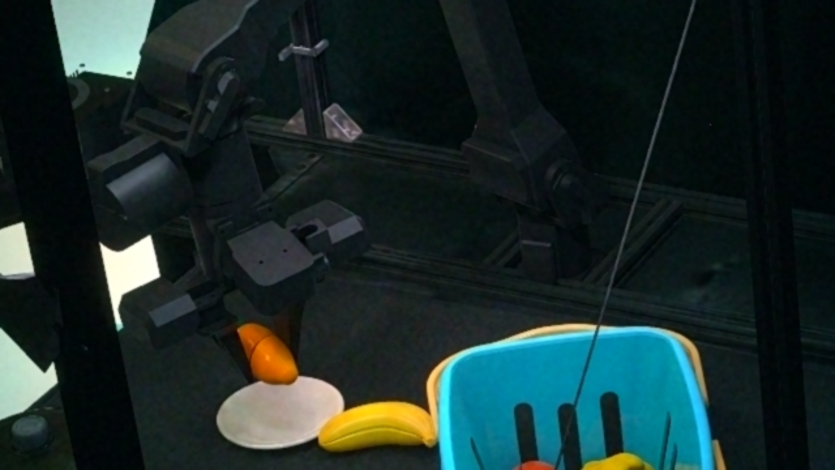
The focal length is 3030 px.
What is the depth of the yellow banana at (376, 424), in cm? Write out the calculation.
Actual size ~ 3.1 cm
Opposite edges: (375, 403), (377, 444)
Size in pixels = sqrt((377 - 375)**2 + (444 - 403)**2) = 41 px
Depth = focal length * actual size / size in pixels = 3030 * 3.1 / 41 = 229.1 cm
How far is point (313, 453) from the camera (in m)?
2.311
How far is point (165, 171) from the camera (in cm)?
213.1
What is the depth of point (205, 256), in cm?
220.1
